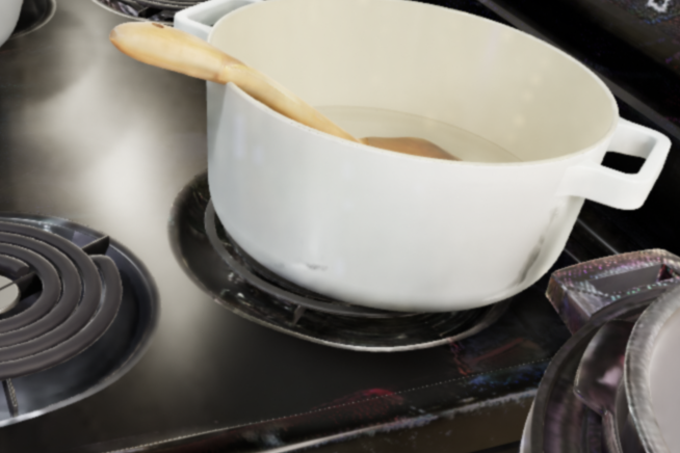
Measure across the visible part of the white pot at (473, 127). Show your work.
Physical size ~ 24.3 cm
Opposite edges: (206, 133), (653, 183)
Size in the image = sqrt((653 - 206)**2 + (183 - 133)**2) = 450 px
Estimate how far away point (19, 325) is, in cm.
50.0
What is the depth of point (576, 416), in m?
0.324
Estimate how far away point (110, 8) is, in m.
0.916
